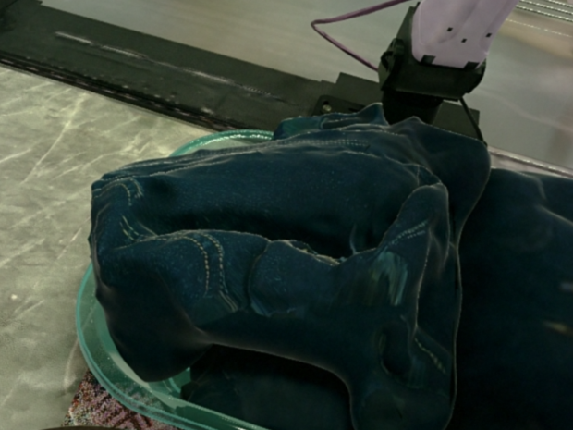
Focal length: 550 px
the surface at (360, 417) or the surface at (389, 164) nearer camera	the surface at (360, 417)
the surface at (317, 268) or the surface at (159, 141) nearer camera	the surface at (317, 268)
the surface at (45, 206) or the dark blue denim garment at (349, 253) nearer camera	the dark blue denim garment at (349, 253)
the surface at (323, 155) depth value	34 cm
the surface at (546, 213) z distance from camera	38 cm
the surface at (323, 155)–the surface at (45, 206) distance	29 cm
